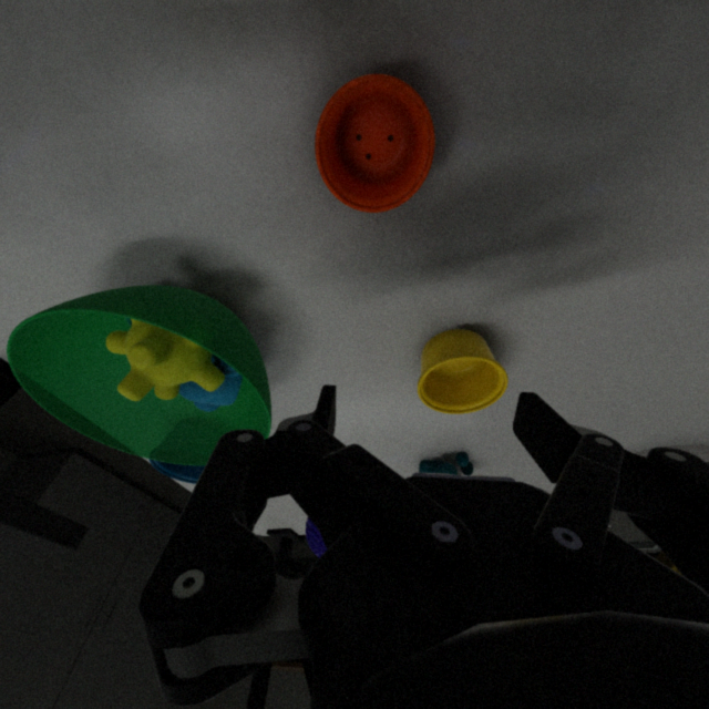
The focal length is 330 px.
Prompt: How far is the small orange cup at [359, 141] located from the yellow cup at [462, 389]? I need it in centimeters.
Response: 19.5

Prompt: What's the camera depth reading for the surface at [582, 409]? I need it in centimeters.
Response: 31.3

Prompt: What's the range from the camera to the small orange cup at [359, 141]? I need it in centimeters.
Response: 17.1

Prompt: For my depth test, please say which of the yellow cup at [462, 389] and the surface at [501, 531] is the farther object.
Response: yellow cup at [462, 389]

Prompt: Looking at this photo, what's the depth of the surface at [474, 165]? I need it in centimeters.
Response: 17.7

Prompt: Looking at this photo, would you say the surface at [380, 137] is nearer to the camera than the surface at [707, 460]? True or false?
Response: true

